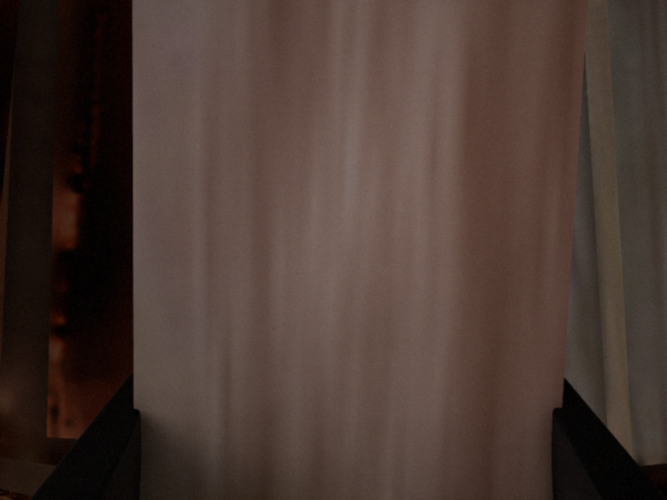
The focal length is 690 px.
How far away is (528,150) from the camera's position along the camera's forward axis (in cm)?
11.2

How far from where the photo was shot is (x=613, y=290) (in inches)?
8.45

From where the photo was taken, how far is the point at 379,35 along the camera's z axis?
0.110 m

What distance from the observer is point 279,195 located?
0.369 feet

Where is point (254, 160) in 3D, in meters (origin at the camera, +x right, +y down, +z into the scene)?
(-0.013, -0.015, 0.112)

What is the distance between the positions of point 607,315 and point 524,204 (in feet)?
0.414

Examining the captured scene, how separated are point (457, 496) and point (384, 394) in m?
0.022

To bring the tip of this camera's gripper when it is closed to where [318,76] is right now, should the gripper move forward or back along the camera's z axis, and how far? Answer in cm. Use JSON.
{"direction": "back", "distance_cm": 1.9}

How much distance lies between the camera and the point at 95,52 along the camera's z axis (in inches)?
8.59

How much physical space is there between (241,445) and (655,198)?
0.489 ft

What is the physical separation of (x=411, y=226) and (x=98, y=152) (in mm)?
142

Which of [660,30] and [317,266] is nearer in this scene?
[317,266]

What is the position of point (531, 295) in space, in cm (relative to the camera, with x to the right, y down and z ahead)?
(3.3, 0.8, 11.4)

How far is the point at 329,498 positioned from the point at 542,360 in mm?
43

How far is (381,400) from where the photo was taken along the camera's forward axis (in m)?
0.116

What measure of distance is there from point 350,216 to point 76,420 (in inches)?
6.33

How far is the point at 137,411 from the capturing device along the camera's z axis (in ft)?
0.380

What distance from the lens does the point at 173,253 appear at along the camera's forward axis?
0.372ft

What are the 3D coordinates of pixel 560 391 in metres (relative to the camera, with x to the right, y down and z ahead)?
(0.038, 0.024, 0.116)

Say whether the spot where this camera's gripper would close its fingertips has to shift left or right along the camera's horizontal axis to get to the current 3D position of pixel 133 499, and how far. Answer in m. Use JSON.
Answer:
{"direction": "left", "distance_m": 0.034}

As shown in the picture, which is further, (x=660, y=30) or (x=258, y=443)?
(x=660, y=30)

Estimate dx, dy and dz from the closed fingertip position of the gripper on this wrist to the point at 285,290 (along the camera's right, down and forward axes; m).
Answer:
(-0.008, -0.019, -0.015)

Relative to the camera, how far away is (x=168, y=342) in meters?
0.115

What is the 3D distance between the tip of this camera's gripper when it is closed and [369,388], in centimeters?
1.5
